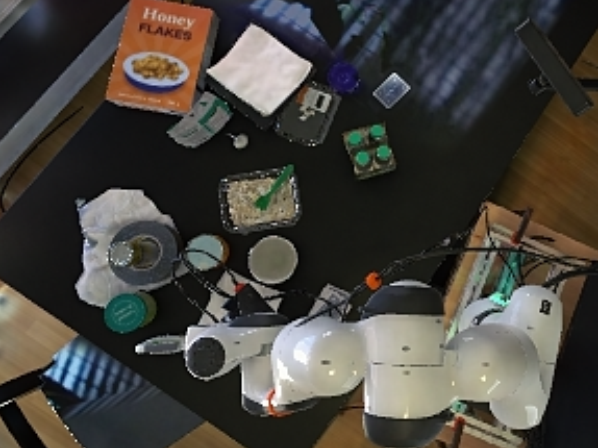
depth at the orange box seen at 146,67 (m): 1.39
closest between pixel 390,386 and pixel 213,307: pixel 390,386
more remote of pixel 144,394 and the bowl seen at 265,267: pixel 144,394
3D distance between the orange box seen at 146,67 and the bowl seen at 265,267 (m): 0.59
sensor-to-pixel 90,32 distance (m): 2.12
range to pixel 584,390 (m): 1.18
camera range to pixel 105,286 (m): 1.43
